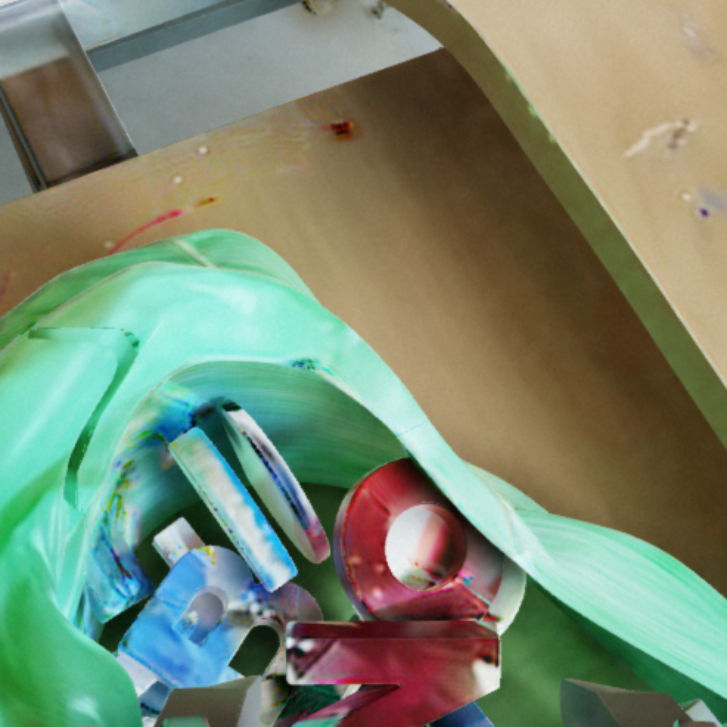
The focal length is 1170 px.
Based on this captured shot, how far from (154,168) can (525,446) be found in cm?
14.7

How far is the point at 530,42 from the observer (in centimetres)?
32.1

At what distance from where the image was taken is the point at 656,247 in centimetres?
29.2

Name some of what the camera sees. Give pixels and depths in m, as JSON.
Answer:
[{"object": "red letter pendant", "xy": [388, 718], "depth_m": 0.263}]

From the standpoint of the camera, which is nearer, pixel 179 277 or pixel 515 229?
pixel 179 277

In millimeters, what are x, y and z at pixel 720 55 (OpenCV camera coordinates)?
(96, -83, 320)

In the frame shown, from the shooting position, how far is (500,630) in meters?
0.278

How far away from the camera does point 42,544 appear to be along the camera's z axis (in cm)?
22.8

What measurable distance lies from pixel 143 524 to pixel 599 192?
0.147 meters

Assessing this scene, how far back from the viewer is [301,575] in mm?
314

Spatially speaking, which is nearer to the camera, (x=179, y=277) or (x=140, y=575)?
(x=179, y=277)

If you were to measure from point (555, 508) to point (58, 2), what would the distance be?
0.245 m

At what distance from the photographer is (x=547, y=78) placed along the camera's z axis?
0.315m

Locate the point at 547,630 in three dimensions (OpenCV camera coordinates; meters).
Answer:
(0.049, 0.071, 0.308)

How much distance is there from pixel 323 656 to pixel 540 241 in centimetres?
16.2

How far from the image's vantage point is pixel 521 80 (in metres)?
0.315

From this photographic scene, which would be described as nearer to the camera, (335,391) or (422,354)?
(335,391)

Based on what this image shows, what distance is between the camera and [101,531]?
0.953 ft
